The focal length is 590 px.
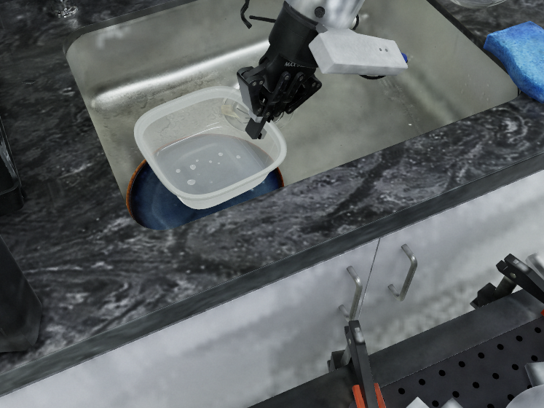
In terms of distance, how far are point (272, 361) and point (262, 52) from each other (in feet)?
1.691

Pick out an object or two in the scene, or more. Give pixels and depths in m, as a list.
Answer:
- clear container (177, 142): 0.806 m
- blue sponge (519, 44): 0.781 m

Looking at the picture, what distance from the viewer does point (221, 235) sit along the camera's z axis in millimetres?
633

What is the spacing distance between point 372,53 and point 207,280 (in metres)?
0.306

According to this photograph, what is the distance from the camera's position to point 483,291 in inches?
30.94

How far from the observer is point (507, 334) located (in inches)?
27.13

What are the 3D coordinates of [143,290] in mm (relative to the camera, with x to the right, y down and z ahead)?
(-130, 88, 593)

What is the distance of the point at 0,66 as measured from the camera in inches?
31.38

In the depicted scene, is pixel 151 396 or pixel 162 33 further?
pixel 162 33

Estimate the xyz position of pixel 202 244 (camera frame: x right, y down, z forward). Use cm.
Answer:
(-7.5, 4.3, 62.6)

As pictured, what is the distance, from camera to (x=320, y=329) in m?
0.835

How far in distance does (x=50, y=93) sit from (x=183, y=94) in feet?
0.826

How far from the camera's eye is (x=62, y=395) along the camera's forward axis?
25.04 inches

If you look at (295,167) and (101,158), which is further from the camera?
(295,167)

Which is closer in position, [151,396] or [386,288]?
[151,396]

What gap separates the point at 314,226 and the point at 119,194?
225mm

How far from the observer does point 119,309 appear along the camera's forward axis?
58.0 centimetres

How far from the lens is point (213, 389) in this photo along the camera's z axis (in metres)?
0.824
